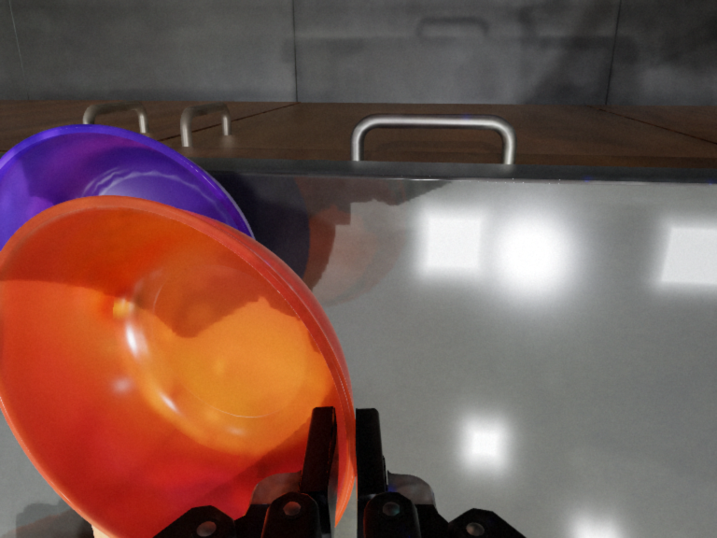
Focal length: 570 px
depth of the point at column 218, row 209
About 28.4 cm.
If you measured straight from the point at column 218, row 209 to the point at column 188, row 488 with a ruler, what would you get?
About 13.1 cm.
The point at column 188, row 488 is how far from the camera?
About 22.9 cm.
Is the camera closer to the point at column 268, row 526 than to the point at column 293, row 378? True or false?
True.
